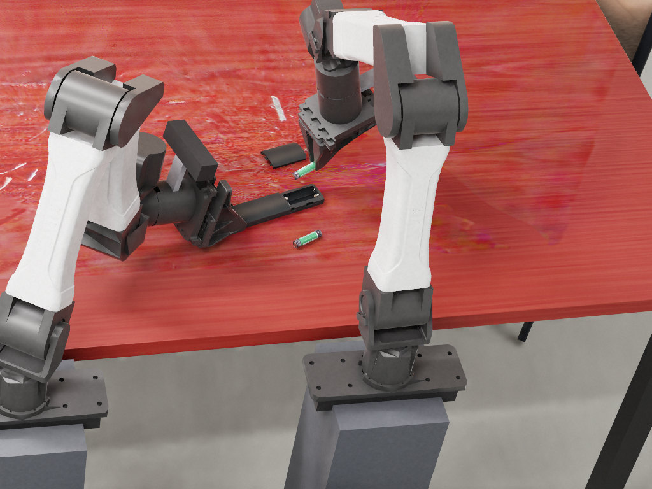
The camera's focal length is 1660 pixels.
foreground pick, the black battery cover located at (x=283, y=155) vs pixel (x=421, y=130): pixel (x=421, y=130)
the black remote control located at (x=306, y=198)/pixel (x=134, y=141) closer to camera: pixel (x=134, y=141)
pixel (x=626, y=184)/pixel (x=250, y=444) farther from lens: pixel (x=250, y=444)
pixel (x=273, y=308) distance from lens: 213cm
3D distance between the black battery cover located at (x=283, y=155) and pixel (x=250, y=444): 75cm
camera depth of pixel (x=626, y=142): 248cm
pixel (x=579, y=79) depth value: 257cm
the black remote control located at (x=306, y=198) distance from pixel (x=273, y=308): 21cm
